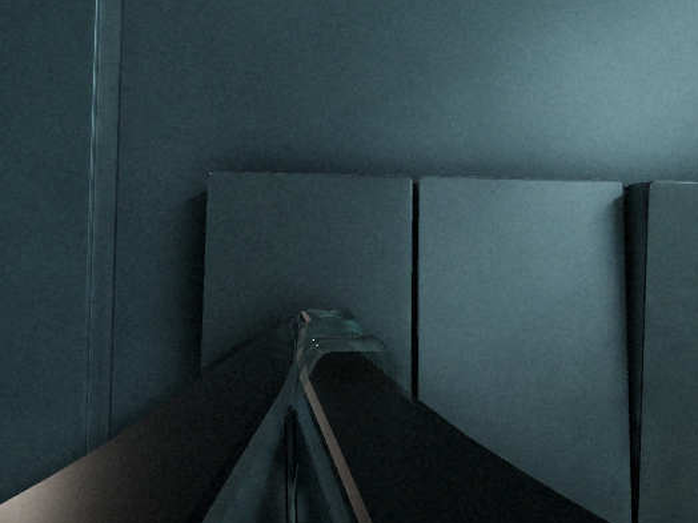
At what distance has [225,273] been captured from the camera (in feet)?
0.334

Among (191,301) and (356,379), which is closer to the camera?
(356,379)

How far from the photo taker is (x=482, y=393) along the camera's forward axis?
102 mm

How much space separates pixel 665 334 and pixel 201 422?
0.215 ft

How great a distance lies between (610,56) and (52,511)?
3.88 inches

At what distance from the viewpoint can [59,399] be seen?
0.323ft

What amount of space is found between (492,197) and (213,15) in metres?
0.048

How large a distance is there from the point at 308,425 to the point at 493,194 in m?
0.054

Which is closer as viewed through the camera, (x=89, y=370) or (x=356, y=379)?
(x=356, y=379)

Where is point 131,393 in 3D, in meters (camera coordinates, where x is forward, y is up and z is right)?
(0.109, -0.019, -0.031)

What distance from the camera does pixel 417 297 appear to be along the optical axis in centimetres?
10.3

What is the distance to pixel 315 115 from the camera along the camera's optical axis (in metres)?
0.112

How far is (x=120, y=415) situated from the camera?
109mm

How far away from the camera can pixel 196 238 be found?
0.110 meters

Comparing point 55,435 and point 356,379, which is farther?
point 55,435

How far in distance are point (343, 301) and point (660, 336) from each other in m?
0.041

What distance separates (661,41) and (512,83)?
23 mm

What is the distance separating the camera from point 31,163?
0.099m

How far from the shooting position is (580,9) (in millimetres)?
113

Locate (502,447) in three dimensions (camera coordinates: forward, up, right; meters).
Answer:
(0.101, -0.024, 0.020)

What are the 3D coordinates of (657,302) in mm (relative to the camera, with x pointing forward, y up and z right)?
(100, -5, 39)
